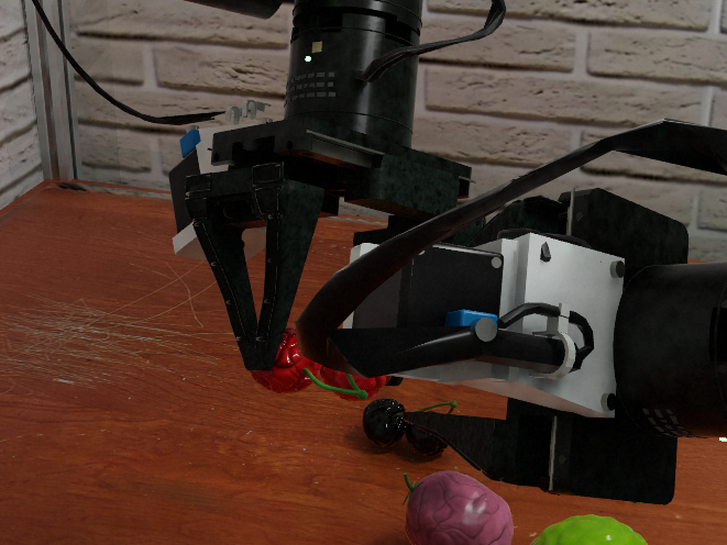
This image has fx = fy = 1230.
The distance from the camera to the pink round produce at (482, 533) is 647 mm.
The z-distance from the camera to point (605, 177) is 1122 mm.
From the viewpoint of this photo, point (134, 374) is 884 mm away.
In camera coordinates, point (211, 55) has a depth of 1176 mm.
